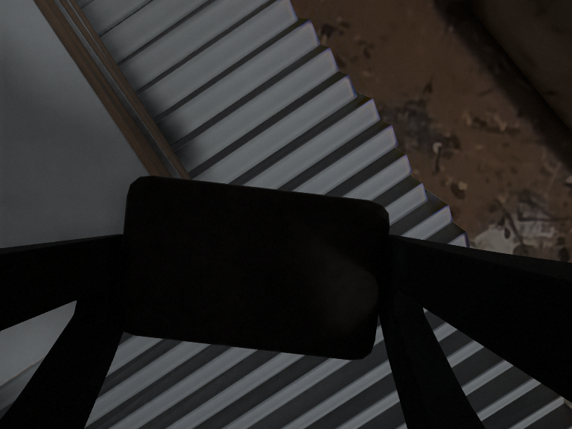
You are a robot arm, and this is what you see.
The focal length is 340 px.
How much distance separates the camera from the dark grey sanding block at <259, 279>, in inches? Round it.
3 in or so.

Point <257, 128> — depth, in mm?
It's 182 mm away.

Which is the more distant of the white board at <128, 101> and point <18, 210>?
The white board at <128, 101> is farther.

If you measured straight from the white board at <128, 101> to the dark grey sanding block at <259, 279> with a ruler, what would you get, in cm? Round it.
My estimate is 12 cm.

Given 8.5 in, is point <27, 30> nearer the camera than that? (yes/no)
yes

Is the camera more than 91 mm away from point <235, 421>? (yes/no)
yes

